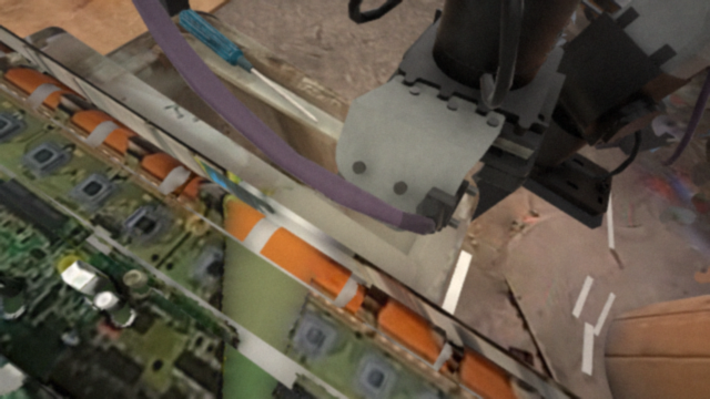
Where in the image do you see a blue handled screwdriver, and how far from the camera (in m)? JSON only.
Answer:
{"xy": [192, 24], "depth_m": 0.328}

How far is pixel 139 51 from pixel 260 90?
0.425 feet

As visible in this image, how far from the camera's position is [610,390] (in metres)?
0.54

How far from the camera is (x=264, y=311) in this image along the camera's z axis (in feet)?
0.63

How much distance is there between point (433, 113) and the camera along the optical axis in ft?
0.45

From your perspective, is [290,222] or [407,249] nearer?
[290,222]

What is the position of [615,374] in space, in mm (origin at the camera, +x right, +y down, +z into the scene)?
(457, 307, 536)

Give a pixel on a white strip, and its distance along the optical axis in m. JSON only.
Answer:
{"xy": [588, 353], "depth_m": 0.560}

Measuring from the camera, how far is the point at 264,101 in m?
0.33

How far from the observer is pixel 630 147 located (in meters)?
0.81

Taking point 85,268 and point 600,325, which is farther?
point 600,325

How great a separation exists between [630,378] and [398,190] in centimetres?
65.9

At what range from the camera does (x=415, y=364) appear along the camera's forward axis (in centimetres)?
19.7

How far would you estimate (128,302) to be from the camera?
0.18 metres

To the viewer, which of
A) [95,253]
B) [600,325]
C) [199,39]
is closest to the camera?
[95,253]

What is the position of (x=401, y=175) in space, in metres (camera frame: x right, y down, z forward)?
(0.019, -0.010, 0.128)

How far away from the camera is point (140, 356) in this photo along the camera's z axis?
0.17 meters

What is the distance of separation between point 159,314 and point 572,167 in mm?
409

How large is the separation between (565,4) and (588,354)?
66.4cm
